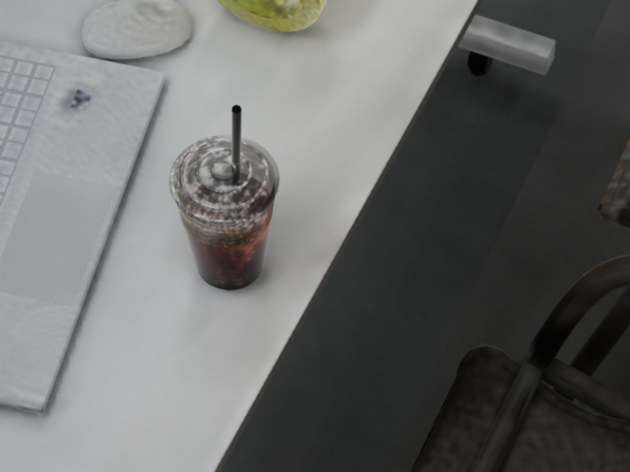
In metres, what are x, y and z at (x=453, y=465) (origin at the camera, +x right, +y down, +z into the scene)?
(0.129, 0.214, 2.225)

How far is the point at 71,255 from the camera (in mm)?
2016

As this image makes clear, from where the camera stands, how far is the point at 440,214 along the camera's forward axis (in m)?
2.878

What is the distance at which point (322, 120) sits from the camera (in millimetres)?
2110

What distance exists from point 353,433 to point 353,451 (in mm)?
23

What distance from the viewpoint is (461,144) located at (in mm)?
2937

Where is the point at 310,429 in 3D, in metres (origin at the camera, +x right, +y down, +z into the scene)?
(-0.005, 0.221, 2.711)

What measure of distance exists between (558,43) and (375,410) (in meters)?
0.588

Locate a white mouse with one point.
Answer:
[120, 29]

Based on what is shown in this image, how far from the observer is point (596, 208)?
2.880 metres

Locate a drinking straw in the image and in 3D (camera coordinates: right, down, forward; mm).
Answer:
(235, 157), at (-64, -63, 1911)

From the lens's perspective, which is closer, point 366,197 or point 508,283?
point 366,197

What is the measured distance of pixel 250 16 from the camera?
7.097 ft

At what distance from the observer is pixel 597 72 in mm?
2999

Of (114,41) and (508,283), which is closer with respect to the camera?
(114,41)

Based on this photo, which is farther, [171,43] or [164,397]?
[171,43]

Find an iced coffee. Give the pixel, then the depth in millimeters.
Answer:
(233, 227), 1911 millimeters

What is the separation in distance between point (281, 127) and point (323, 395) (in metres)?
0.690

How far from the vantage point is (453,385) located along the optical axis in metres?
2.290

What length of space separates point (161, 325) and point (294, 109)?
253 millimetres
